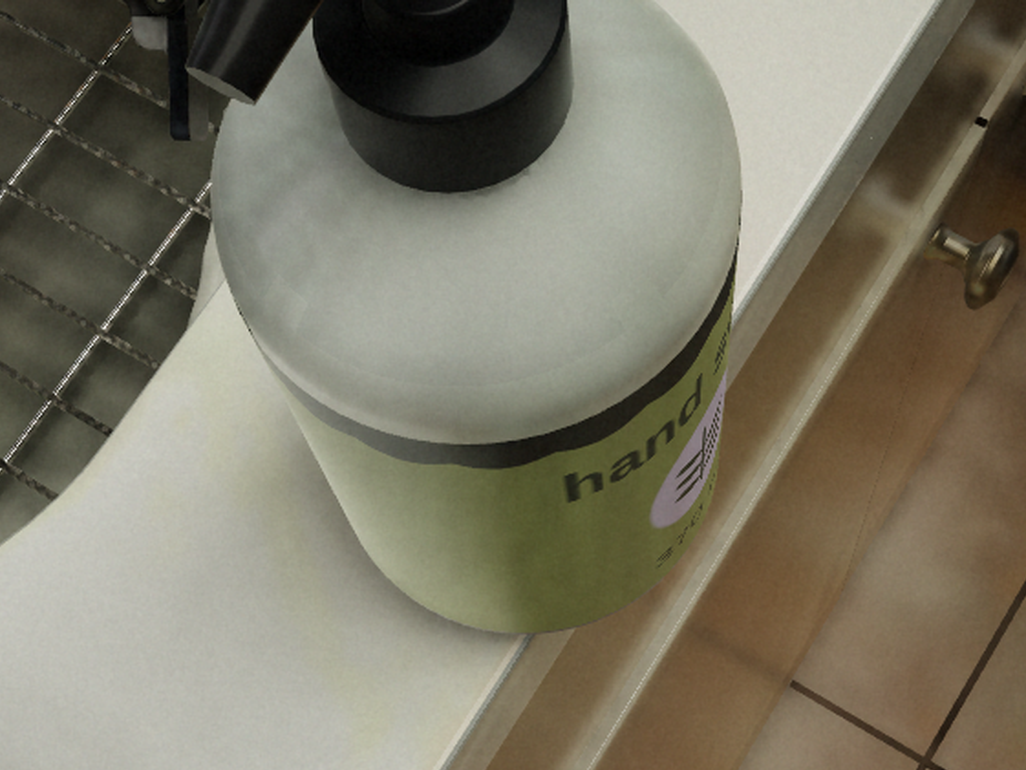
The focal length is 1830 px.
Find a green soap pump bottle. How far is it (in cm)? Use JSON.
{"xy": [425, 244], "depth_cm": 21.2}
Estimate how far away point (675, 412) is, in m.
0.247
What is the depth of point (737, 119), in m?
0.356
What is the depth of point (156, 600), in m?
0.335
